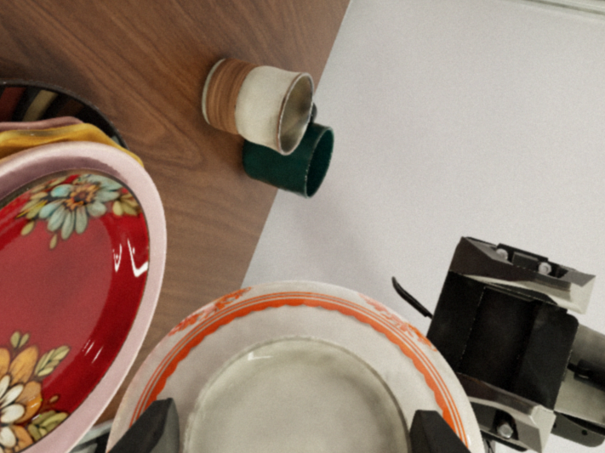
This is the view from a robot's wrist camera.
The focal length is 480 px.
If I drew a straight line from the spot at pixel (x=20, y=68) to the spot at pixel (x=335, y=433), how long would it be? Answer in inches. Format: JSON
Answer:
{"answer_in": 10.3}
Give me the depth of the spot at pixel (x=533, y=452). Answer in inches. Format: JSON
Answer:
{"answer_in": 26.3}
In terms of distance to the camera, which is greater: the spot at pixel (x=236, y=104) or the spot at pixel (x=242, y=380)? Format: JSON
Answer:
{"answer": "spot at pixel (x=236, y=104)"}
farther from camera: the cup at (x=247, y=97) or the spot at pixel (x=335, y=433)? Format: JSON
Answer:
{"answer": "cup at (x=247, y=97)"}
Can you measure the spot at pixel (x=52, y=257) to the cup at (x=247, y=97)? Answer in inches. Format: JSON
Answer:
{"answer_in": 9.0}
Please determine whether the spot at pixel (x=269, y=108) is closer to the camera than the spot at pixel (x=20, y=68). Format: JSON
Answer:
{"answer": false}
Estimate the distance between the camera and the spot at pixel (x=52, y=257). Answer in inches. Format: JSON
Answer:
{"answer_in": 10.2}
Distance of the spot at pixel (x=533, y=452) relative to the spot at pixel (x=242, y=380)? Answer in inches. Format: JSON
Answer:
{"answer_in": 27.7}
